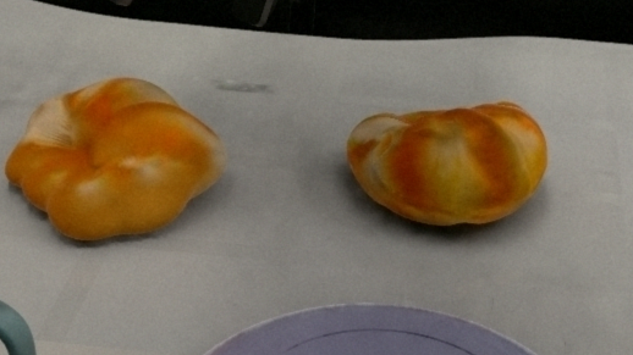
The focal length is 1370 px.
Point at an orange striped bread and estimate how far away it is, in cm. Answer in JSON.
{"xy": [453, 181], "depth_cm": 68.7}
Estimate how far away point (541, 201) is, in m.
0.74
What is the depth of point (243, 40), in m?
0.91
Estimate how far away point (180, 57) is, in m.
0.88
